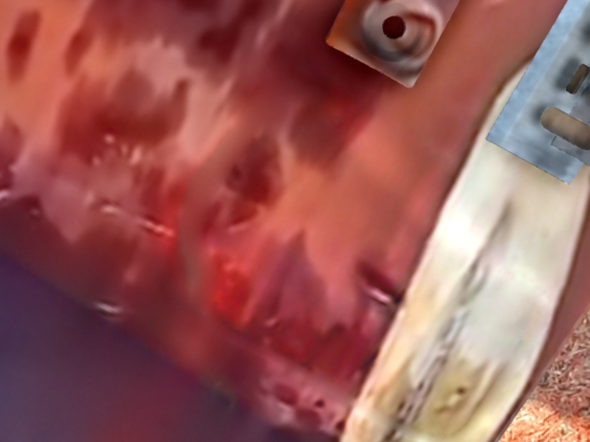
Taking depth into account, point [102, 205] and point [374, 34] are 4.0 in apart.
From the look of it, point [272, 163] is 7.0 in from the camera.
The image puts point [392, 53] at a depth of 6.5 in.
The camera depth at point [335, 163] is 6.9 in.
